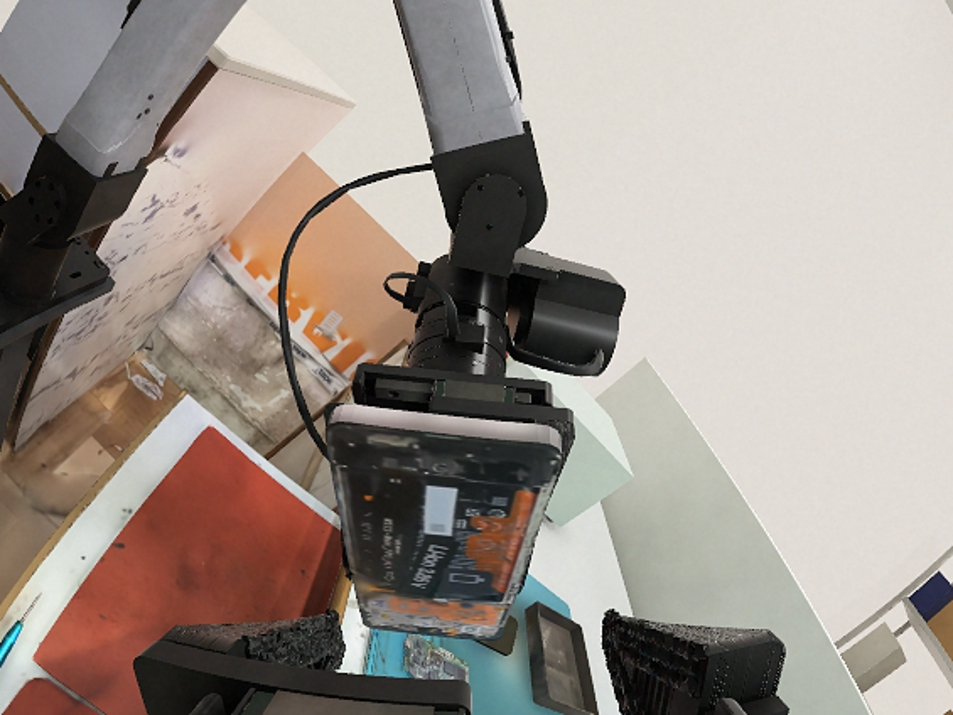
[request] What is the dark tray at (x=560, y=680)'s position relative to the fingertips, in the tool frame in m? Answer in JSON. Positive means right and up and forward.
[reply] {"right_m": 0.084, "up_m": -0.225, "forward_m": 0.292}
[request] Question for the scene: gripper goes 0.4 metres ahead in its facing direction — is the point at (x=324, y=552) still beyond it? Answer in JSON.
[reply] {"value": false}
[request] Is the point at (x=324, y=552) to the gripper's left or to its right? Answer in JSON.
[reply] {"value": "left"}
